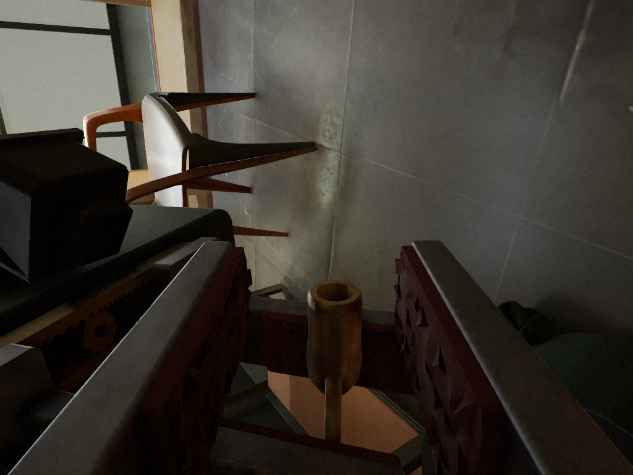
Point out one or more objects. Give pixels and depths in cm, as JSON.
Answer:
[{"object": "chair", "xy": [163, 108], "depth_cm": 122.2}, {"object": "metal fitting", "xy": [337, 356], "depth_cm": 7.0}]

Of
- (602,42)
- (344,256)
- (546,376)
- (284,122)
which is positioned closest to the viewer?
(546,376)

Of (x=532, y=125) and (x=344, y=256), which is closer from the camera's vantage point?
(x=532, y=125)

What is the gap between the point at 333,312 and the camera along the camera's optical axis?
67mm

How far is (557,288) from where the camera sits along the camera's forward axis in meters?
0.742

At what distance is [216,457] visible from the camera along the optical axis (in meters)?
0.060

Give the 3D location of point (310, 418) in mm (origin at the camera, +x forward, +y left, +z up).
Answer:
(1489, 22, -668)

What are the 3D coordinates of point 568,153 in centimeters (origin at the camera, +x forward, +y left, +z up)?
(68.3, -42.7, 14.3)

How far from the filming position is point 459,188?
0.874m

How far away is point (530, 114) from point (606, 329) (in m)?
0.395

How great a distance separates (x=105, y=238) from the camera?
8.9cm

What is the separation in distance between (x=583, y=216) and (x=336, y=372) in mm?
760

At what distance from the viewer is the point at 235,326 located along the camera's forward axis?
2.53 inches

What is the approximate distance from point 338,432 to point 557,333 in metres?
0.835

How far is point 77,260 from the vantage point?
0.273 ft

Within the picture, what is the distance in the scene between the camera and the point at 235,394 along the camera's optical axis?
1712 mm

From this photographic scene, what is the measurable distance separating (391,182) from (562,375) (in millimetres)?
617

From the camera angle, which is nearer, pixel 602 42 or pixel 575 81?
pixel 602 42
